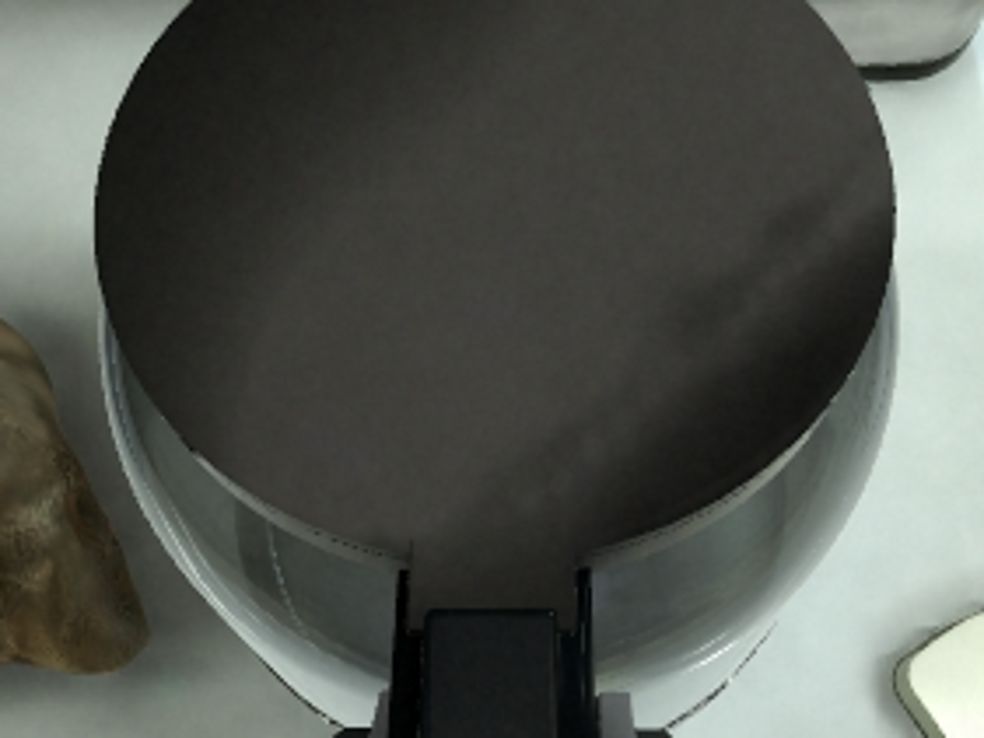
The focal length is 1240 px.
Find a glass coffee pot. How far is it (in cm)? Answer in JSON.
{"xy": [499, 435], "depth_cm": 16.5}
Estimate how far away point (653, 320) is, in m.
0.174
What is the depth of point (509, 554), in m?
0.157
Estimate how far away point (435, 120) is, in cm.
19.0
